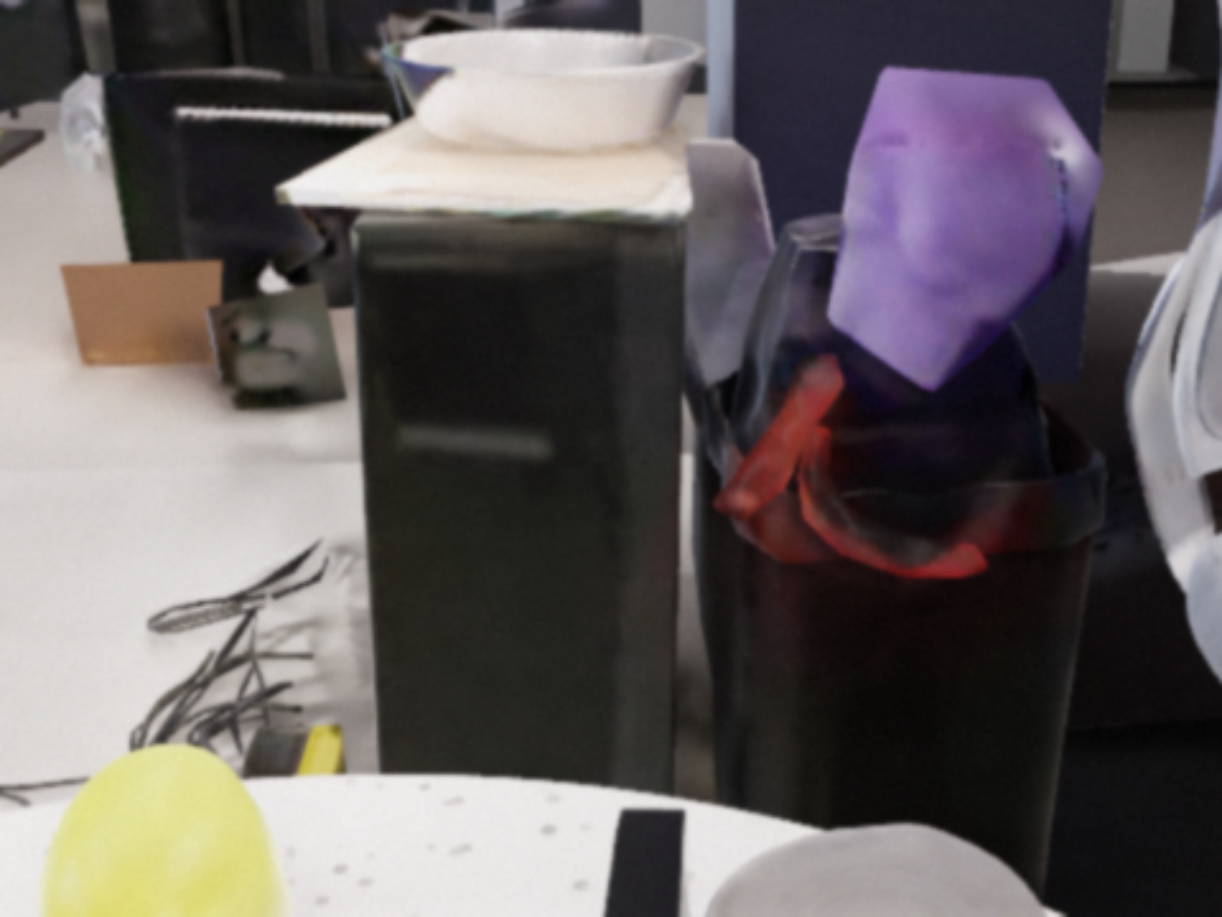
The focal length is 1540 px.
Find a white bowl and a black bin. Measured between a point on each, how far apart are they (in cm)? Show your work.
White bowl: at (558, 90), depth ≈ 99.4 cm
Black bin: at (864, 449), depth ≈ 88.9 cm
Offset across the image ≈ 29.7 cm
Depth offset = 99.4 - 88.9 = 10.5 cm
Straight-line distance = sqrt(offset across the image^2 + depth offset^2) = sqrt(29.7^2 + 10.5^2) = 31.5 cm
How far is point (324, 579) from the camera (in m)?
1.68
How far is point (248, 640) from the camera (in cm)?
154.8
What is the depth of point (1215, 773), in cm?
132.3
